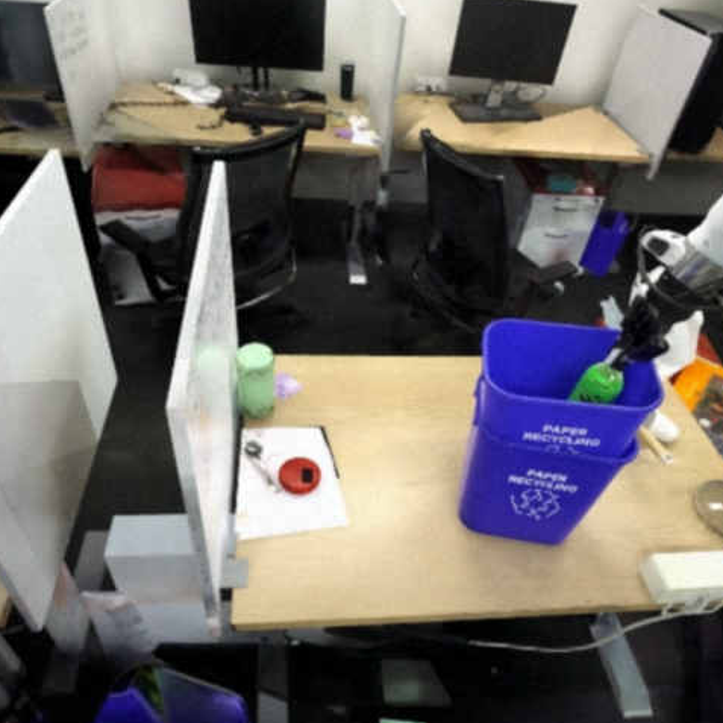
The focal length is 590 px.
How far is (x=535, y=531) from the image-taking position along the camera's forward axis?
119.2cm

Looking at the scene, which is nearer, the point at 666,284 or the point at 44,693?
the point at 666,284

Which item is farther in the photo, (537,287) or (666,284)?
(537,287)

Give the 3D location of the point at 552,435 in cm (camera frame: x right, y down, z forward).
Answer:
(32.0, 12.5, 99.3)

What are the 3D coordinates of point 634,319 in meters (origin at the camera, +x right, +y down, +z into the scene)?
(0.434, -0.067, 0.946)

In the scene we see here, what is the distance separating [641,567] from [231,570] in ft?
2.665

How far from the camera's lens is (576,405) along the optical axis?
923 mm

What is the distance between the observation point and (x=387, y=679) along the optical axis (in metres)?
1.673

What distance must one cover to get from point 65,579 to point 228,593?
26.96 inches

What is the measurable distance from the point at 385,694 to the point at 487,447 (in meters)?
0.988

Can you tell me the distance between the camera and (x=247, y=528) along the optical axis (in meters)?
1.189

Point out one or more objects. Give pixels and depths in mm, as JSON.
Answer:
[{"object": "white rectangular sheet", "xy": [281, 443], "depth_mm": 1364}, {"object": "white box", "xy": [664, 582], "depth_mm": 1126}, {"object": "blue paper recycling bin", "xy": [529, 507], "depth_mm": 1136}]

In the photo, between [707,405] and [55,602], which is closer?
[55,602]

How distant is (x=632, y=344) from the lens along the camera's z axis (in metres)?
0.932

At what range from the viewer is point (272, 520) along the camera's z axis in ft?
3.961

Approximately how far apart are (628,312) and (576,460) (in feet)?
0.863

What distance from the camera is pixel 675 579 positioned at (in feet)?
3.699

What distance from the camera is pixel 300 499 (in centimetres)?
125.2
